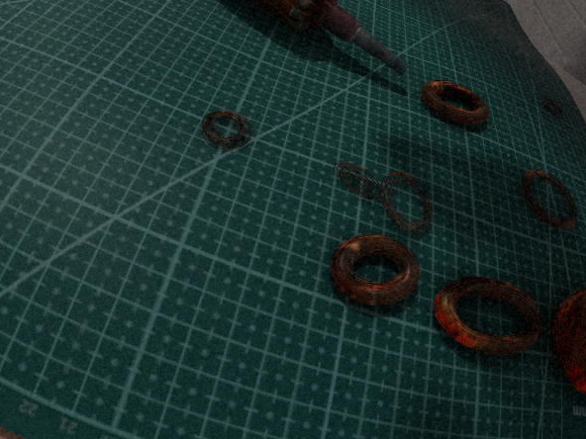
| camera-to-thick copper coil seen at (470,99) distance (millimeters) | 211 |
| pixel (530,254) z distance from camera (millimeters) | 171 |
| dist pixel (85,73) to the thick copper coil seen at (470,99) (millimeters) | 178 |
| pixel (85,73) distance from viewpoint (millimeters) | 144 |
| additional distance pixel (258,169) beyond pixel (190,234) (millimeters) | 23 |
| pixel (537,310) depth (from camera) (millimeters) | 150 |
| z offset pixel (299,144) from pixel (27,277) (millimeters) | 61 |
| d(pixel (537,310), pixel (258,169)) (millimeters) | 115 |
